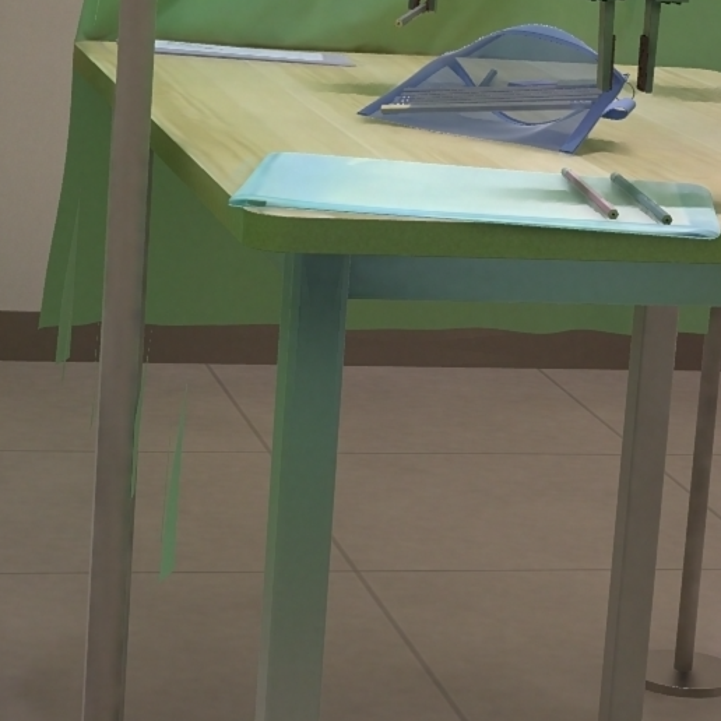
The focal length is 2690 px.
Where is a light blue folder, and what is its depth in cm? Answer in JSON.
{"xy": [521, 187], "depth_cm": 197.7}
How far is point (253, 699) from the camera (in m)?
3.023
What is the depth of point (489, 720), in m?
3.012
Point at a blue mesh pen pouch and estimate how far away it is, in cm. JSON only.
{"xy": [507, 81], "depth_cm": 225.4}
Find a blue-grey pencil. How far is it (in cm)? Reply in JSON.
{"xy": [657, 210], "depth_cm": 186.7}
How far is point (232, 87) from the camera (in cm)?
247.3
